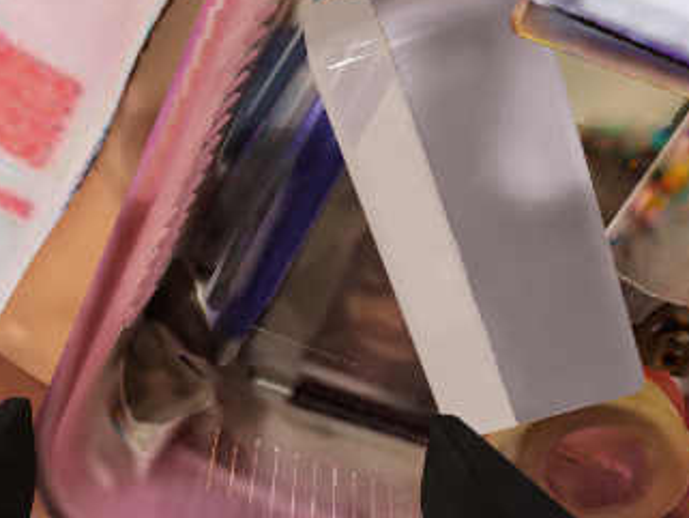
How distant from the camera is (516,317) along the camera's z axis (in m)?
0.17

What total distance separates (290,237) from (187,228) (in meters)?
0.02

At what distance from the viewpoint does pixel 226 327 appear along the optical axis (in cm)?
19.8

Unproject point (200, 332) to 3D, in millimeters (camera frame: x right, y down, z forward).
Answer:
(-33, 16, 198)

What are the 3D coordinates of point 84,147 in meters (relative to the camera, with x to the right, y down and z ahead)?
(-0.056, -0.024, 0.184)

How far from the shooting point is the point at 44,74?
172 millimetres

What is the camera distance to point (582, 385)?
0.568 ft

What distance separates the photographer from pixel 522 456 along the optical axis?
0.19 metres

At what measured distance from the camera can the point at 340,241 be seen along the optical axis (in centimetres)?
20.1

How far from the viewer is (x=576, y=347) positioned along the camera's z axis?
0.555 feet

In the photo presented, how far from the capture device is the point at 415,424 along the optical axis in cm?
21.5

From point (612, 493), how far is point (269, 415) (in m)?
0.07

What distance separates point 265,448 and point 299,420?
0.043 feet

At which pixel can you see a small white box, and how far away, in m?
[522, 192], 0.154 m

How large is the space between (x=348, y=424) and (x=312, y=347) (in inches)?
0.77
